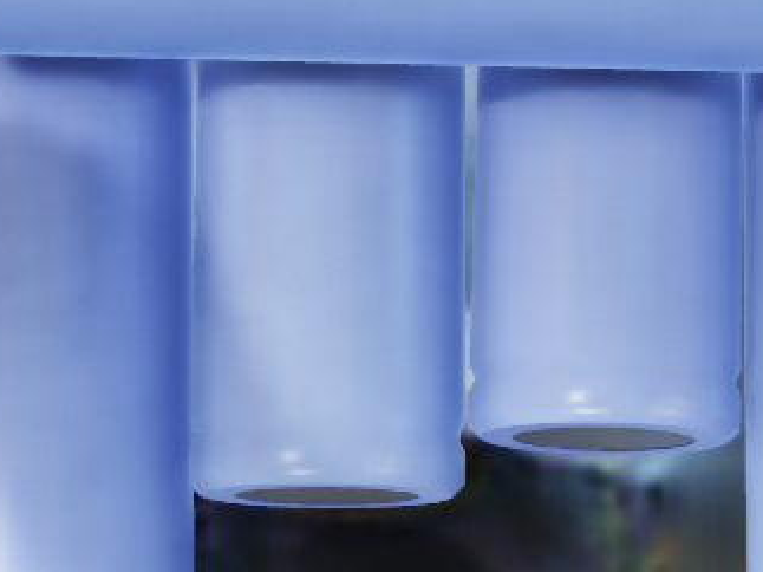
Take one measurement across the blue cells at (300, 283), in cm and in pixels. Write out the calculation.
True size ≈ 1.8 cm
Endpoints: (194, 283), (464, 283)
Apparent size = 464 - 194 = 270 px
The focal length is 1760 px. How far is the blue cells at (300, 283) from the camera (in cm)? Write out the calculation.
Depth = focal length · true size / apparent size = 1760 · 1.8 / 270 = 11.7 cm
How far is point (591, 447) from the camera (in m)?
0.126
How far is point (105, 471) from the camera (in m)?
0.111
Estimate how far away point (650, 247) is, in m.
0.113
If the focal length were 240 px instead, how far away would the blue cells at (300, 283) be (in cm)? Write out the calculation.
Depth = focal length · true size / apparent size = 240 · 1.8 / 270 = 1.6 cm
